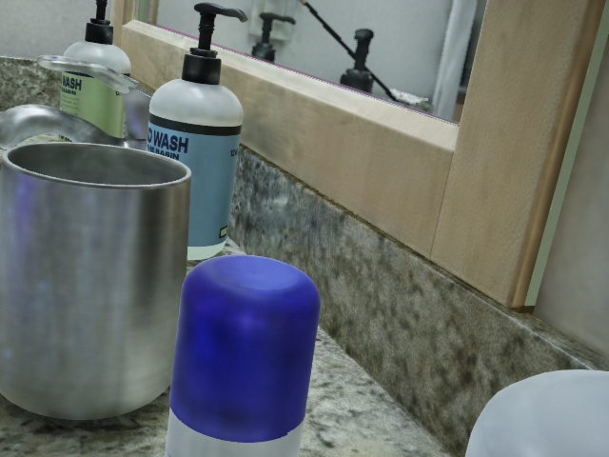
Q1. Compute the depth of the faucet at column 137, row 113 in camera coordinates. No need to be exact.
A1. Approx. 62 centimetres.

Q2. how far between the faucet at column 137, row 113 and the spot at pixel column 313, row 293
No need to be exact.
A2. Approx. 48 centimetres.

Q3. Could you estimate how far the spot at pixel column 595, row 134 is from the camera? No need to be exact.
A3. Approx. 28 centimetres.

